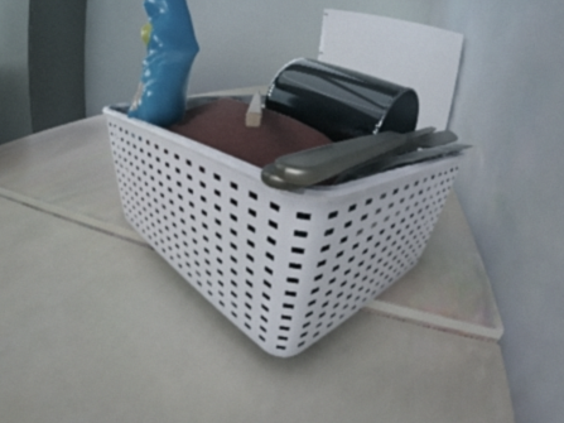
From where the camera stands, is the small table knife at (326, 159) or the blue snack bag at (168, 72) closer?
the small table knife
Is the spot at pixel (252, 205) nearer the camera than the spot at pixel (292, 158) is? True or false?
false
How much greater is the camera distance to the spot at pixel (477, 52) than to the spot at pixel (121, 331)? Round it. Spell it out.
twenty-four centimetres
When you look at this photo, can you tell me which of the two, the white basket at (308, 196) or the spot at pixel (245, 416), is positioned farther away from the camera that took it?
the spot at pixel (245, 416)
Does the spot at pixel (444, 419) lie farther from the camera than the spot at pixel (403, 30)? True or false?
false
